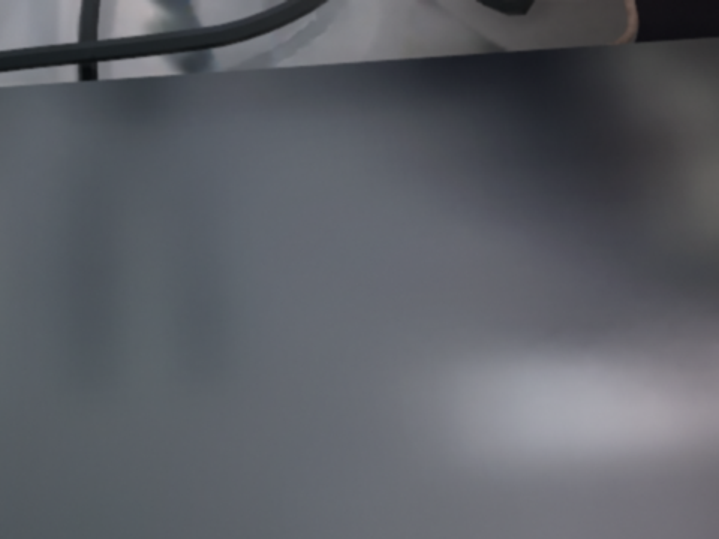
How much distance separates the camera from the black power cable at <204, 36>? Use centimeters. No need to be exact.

51 centimeters.

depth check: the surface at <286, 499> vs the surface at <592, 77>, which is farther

The surface at <592, 77>.

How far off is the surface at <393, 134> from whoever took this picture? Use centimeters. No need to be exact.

49 centimeters.

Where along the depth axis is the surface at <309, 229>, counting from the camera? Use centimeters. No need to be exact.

48 centimeters.

